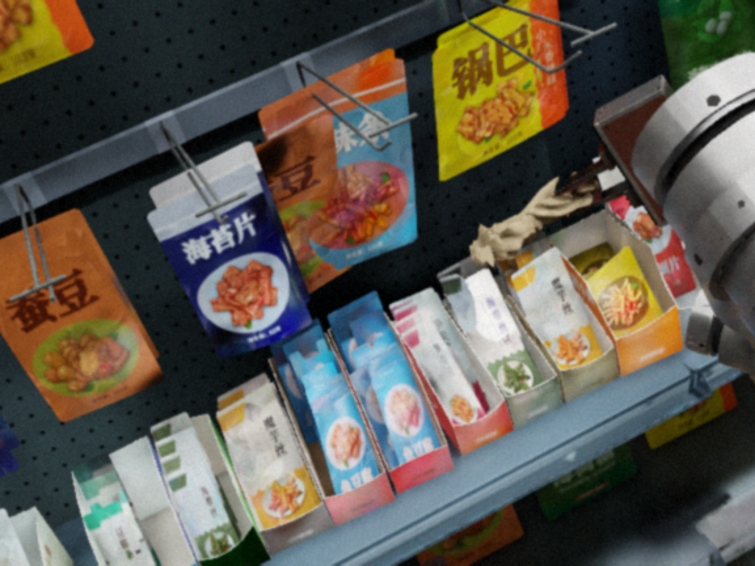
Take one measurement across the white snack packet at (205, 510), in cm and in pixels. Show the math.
Real size ≈ 4.4 cm
Endpoints: (185, 520), (221, 503)
Size in the image = √((221 − 185)² + (520 − 503)²) = 40 px
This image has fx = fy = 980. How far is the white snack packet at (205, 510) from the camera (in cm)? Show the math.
Distance = focal length × real size / size in the image = 980 × 4.4 / 40 = 107.8 cm
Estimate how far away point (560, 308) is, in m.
1.20
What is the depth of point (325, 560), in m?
1.09
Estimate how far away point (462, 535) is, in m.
1.42
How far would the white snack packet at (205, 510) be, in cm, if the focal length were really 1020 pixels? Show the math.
Distance = focal length × real size / size in the image = 1020 × 4.4 / 40 = 112.2 cm
